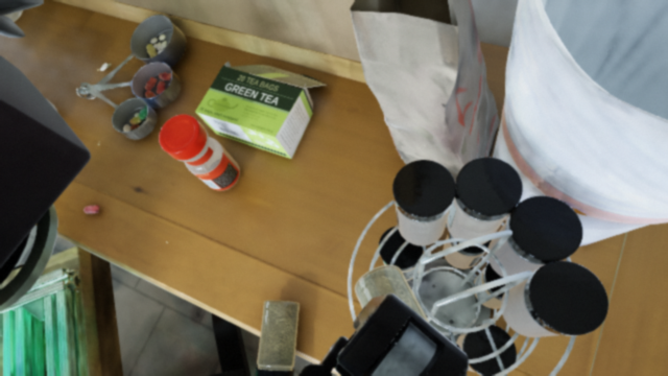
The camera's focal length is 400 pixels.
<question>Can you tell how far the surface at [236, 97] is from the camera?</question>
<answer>557mm.</answer>
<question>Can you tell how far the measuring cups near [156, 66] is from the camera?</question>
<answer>666mm.</answer>
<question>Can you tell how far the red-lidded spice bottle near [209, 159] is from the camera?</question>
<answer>513mm.</answer>
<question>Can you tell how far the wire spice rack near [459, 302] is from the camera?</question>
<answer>470mm.</answer>
